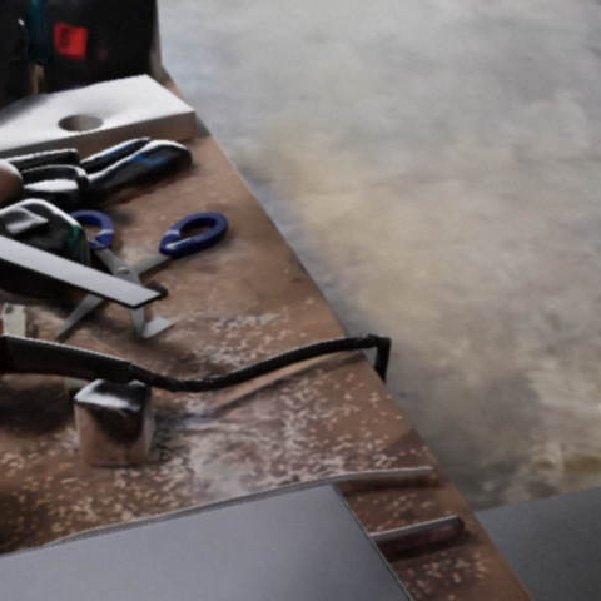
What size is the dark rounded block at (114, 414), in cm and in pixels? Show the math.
Real size ≈ 3.9 cm
Endpoints: (114, 383), (114, 465)
Size in the image = 465 - 383 = 82 px
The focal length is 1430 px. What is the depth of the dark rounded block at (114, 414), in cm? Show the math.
Distance from the camera = focal length · real size / size in the image = 1430 · 3.9 / 82 = 68.0 cm
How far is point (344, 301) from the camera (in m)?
2.443
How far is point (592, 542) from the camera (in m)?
1.203
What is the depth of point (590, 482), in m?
1.959
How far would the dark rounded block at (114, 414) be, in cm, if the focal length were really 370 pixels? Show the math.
Distance from the camera = focal length · real size / size in the image = 370 · 3.9 / 82 = 17.6 cm
